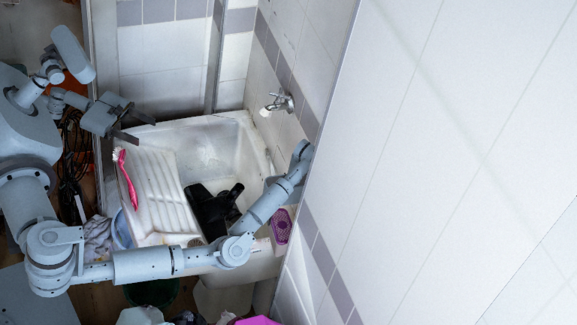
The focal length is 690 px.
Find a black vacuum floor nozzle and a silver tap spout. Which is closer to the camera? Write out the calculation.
Black vacuum floor nozzle: pixel (208, 213), depth ~ 239.6 cm
Silver tap spout: pixel (289, 106), depth ~ 201.2 cm
Comparison: 201.2 < 239.6
Closer: silver tap spout
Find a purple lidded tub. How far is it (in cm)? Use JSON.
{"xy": [280, 249], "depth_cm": 201.5}
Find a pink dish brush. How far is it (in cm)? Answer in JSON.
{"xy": [118, 159], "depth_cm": 217.0}
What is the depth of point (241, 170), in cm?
249.2
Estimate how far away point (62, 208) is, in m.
2.789
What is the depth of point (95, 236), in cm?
269.8
